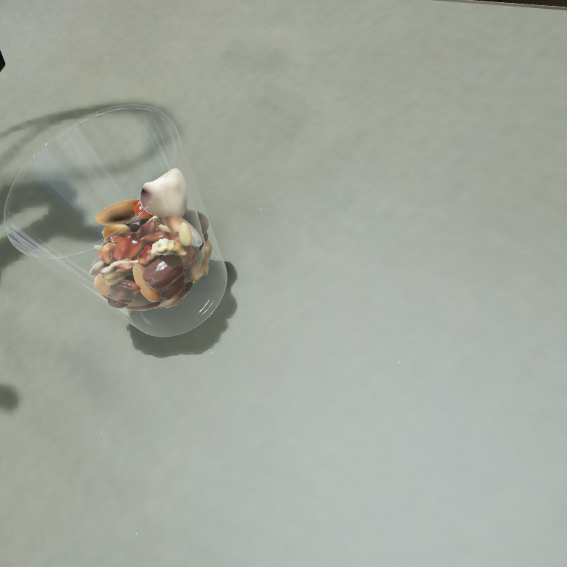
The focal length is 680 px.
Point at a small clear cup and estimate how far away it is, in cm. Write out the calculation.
Position in the image: (100, 160)
Opposite edges: (39, 147), (226, 270)
Size in pixels = √((226 - 39)² + (270 - 147)²) = 224 px
Physical size ≈ 9.4 cm
Depth = focal length × physical size / size in pixels = 680 × 9.4 / 224 = 28.5 cm
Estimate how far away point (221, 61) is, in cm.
40.6
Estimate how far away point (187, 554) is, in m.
0.243
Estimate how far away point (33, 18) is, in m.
0.545
